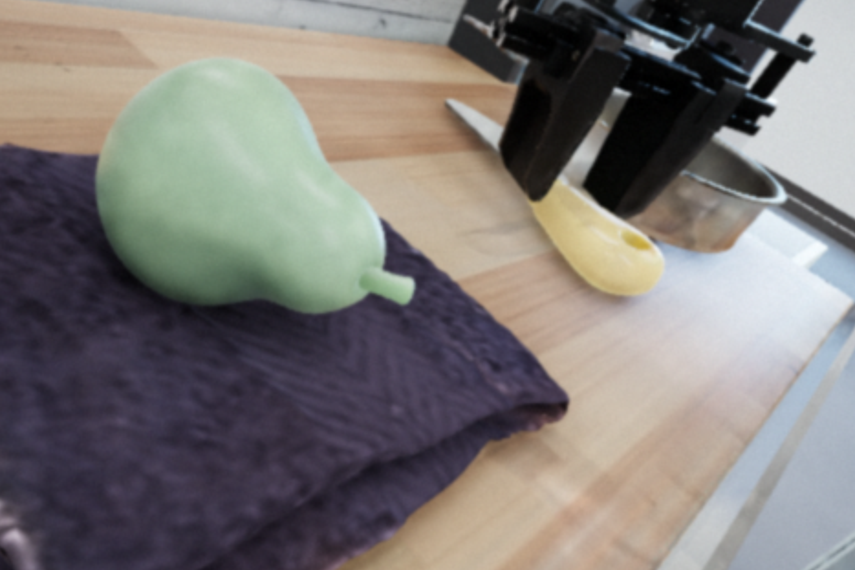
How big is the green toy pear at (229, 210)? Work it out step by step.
True span ≈ 4.0 cm
Opposite edges: (144, 88), (299, 311)
Apparent span = √((299 - 144)² + (311 - 88)²) = 272 px
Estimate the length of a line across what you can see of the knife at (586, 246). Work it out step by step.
True span ≈ 2.2 cm
Opposite edges: (571, 265), (614, 214)
Apparent span = √((614 - 571)² + (265 - 214)²) = 67 px
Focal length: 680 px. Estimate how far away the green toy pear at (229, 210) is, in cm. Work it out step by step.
Distance from the camera = focal length × true span / apparent span = 680 × 4.0 / 272 = 10.0 cm
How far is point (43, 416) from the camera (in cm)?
9.1
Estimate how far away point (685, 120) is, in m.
0.20
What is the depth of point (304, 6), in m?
0.30
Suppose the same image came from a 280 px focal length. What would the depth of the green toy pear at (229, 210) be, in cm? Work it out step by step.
Distance from the camera = focal length × true span / apparent span = 280 × 4.0 / 272 = 4.1 cm
